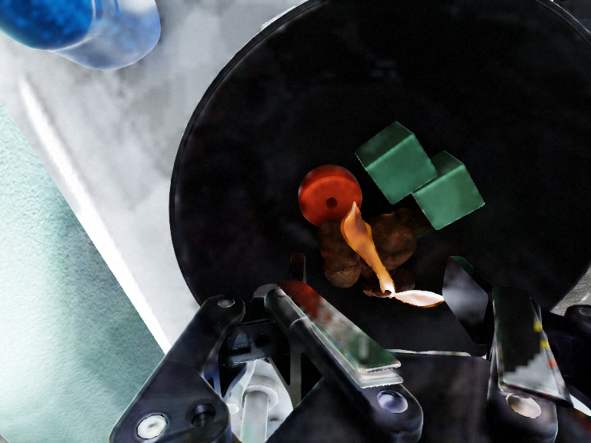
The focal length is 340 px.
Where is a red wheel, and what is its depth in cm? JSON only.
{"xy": [320, 198], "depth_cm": 17.1}
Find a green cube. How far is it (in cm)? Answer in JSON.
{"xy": [451, 202], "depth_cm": 16.1}
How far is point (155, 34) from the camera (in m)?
0.159
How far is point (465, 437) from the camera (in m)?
0.068
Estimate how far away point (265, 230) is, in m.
0.191
